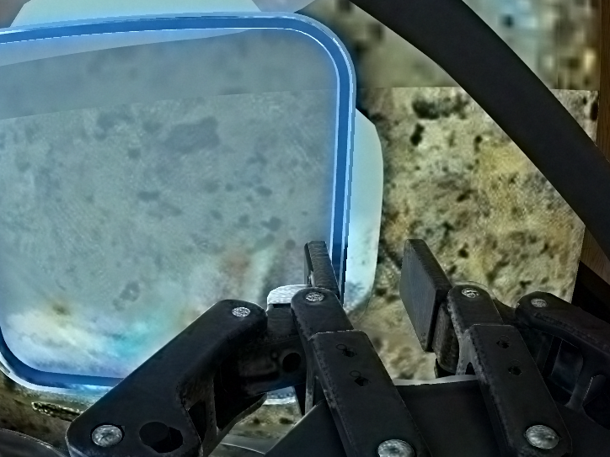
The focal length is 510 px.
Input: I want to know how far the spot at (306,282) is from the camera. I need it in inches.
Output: 6.3 in.
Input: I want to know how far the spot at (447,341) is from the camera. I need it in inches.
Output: 5.1 in.
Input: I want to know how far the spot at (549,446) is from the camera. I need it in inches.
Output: 2.8 in.
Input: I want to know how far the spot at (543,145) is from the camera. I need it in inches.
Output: 1.5 in.
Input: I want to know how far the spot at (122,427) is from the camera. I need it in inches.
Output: 3.1 in.
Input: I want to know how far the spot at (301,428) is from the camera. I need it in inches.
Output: 3.3 in.
